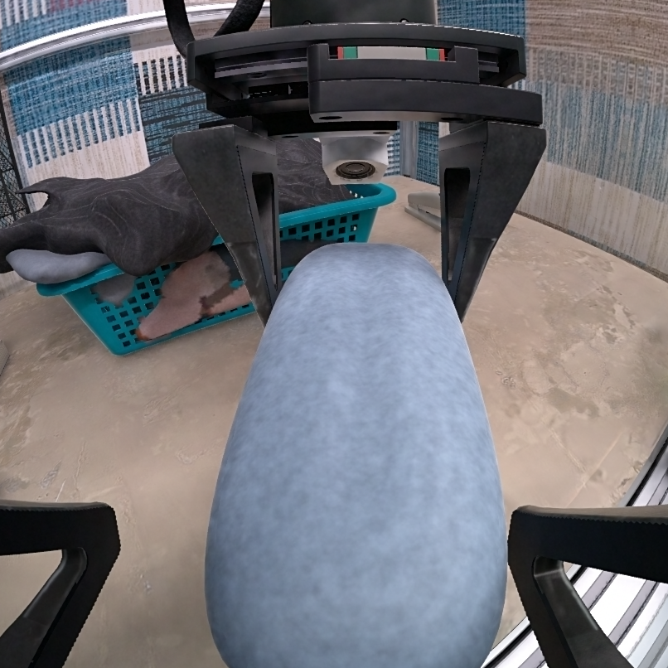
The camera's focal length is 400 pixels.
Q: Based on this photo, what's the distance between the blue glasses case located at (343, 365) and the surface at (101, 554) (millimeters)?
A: 72 millimeters
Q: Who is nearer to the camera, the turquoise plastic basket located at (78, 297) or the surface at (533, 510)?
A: the surface at (533, 510)
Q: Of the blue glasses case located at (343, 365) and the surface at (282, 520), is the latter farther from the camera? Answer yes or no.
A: no
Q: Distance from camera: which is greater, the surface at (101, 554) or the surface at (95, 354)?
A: the surface at (95, 354)
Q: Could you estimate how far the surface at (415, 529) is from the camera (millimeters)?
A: 61 millimeters
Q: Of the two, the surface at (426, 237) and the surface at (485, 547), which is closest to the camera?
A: the surface at (485, 547)
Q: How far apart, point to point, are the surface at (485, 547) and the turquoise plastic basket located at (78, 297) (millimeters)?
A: 343 millimeters
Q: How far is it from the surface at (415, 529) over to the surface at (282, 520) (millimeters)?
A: 23 millimeters
